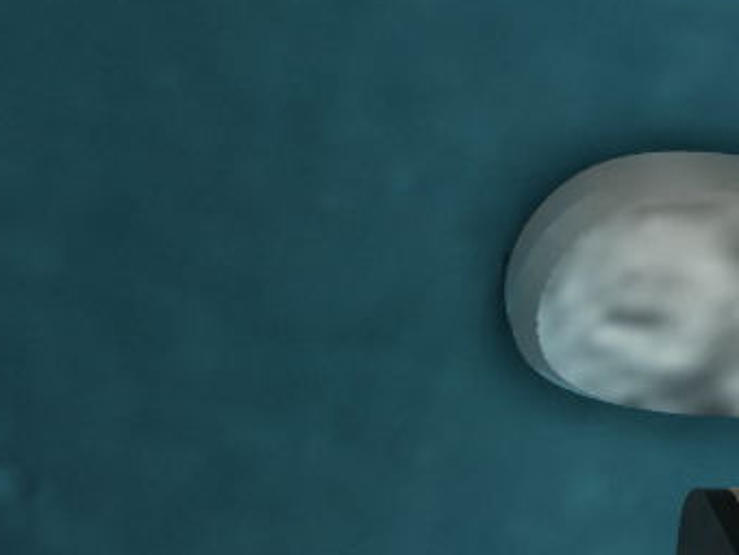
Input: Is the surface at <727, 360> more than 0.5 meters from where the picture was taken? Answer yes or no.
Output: No.
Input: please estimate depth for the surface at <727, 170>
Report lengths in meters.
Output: It's about 0.241 meters away.
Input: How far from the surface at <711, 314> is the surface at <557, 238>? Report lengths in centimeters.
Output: Roughly 2.4 centimeters.
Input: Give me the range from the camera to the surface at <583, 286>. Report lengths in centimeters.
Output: 24.2 centimeters or so.
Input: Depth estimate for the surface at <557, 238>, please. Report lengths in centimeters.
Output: Close to 24.1 centimeters.
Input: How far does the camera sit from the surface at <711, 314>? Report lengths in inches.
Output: Somewhere near 9.7 inches.
